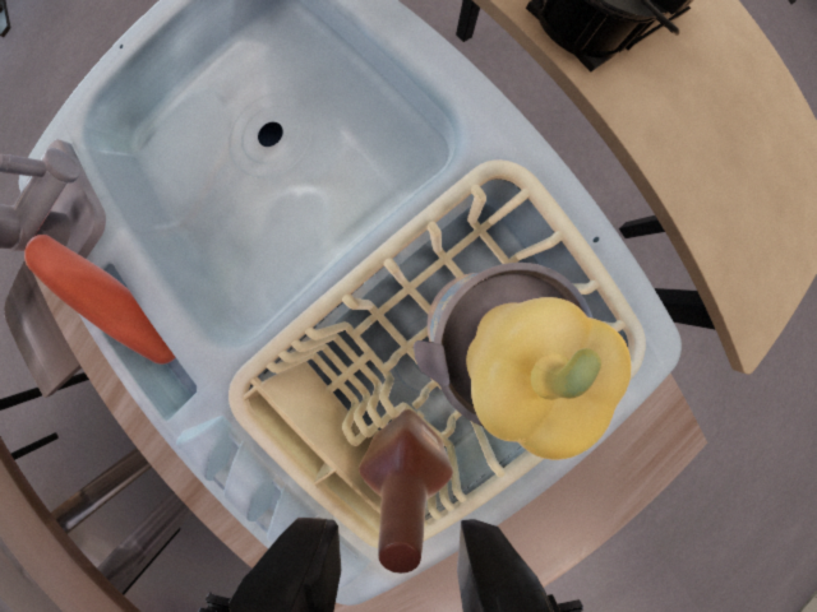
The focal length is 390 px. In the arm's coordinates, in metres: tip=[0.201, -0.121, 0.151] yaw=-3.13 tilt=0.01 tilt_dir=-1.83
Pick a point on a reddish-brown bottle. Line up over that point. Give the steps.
Reddish-brown bottle: pixel (405, 481)
Going straight down, the gripper lands at: (403, 433)
Gap right in the picture ≈ 0.002 m
Gap up in the picture ≈ 0.005 m (as if seen from straight overhead; perspective puts the point's pixel below the landing spot)
Picture right, in the arm's axes = (cos(yaw), sin(yaw)) = (cos(-3.13), sin(-3.13)) = (-1.000, -0.012)
Picture up, in the arm's axes = (-sin(yaw), cos(yaw)) = (0.012, -1.000)
Move = gap right × picture right + gap up × picture up = 0.002 × (-1.000, -0.012) + 0.005 × (0.012, -1.000) = (-0.002, -0.005) m
Target = tip + move = (0.201, -0.121) + (-0.002, -0.005) = (0.199, -0.126) m
Length of the move = √((-0.002)² + (-0.005)²) = 0.005 m
Lined up already (within 0.02 m)? 0.005 < 0.02, so yes
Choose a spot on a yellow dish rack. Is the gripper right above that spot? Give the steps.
Yellow dish rack: pixel (271, 408)
Going straight down, the gripper lands at: (403, 433)
Gap right in the picture ≈ -0.072 m
Gap up in the picture ≈ 0.018 m
Picture right, in the arm's axes = (cos(yaw), sin(yaw)) = (cos(-3.13), sin(-3.13)) = (-1.000, -0.012)
Picture up, in the arm's axes = (-sin(yaw), cos(yaw)) = (0.012, -1.000)
Move = gap right × picture right + gap up × picture up = -0.072 × (-1.000, -0.012) + 0.018 × (0.012, -1.000) = (0.072, -0.017) m
Target = tip + move = (0.201, -0.121) + (0.072, -0.017) = (0.273, -0.138) m
Length of the move = √(0.072² + (-0.017)²) = 0.074 m
Lined up (within 0.02 m)? 0.074 ≥ 0.02, so no
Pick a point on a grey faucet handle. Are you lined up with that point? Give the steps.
Grey faucet handle: pixel (63, 172)
Going straight down, the gripper lands at: (403, 433)
Gap right in the picture ≈ -0.167 m
Gap up in the picture ≈ 0.143 m
Picture right, in the arm's axes = (cos(yaw), sin(yaw)) = (cos(-3.13), sin(-3.13)) = (-1.000, -0.012)
Picture up, in the arm's axes = (-sin(yaw), cos(yaw)) = (0.012, -1.000)
Move = gap right × picture right + gap up × picture up = -0.167 × (-1.000, -0.012) + 0.143 × (0.012, -1.000) = (0.169, -0.141) m
Target = tip + move = (0.201, -0.121) + (0.169, -0.141) = (0.370, -0.262) m
Length of the move = √(0.169² + (-0.141)²) = 0.220 m
Lined up (within 0.02 m)? 0.220 ≥ 0.02, so no
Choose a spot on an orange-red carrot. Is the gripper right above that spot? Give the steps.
Orange-red carrot: pixel (55, 273)
Going straight down, the gripper lands at: (403, 433)
Gap right in the picture ≈ -0.177 m
Gap up in the picture ≈ 0.093 m
Picture right, in the arm's axes = (cos(yaw), sin(yaw)) = (cos(-3.13), sin(-3.13)) = (-1.000, -0.012)
Picture up, in the arm's axes = (-sin(yaw), cos(yaw)) = (0.012, -1.000)
Move = gap right × picture right + gap up × picture up = -0.177 × (-1.000, -0.012) + 0.093 × (0.012, -1.000) = (0.178, -0.091) m
Target = tip + move = (0.201, -0.121) + (0.178, -0.091) = (0.379, -0.212) m
Length of the move = √(0.178² + (-0.091)²) = 0.200 m
Lined up (within 0.02 m)? 0.200 ≥ 0.02, so no
